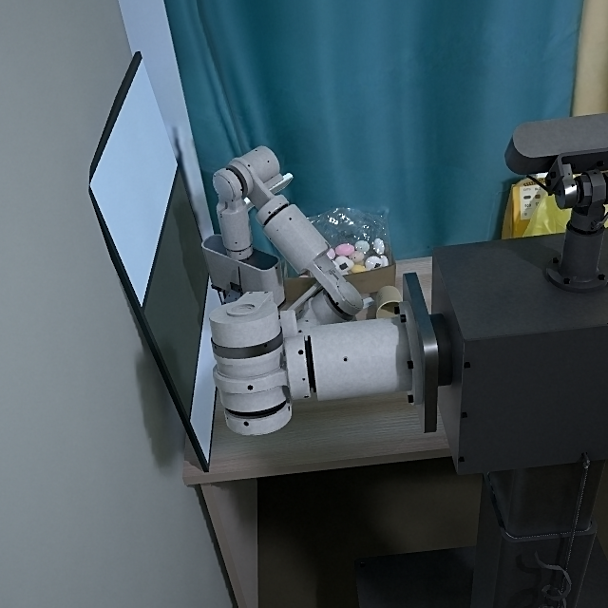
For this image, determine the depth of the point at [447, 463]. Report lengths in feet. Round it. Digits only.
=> 7
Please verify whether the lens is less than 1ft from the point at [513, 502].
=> No.
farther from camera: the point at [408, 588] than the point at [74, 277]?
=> Yes.
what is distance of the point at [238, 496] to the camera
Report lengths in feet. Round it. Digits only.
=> 6
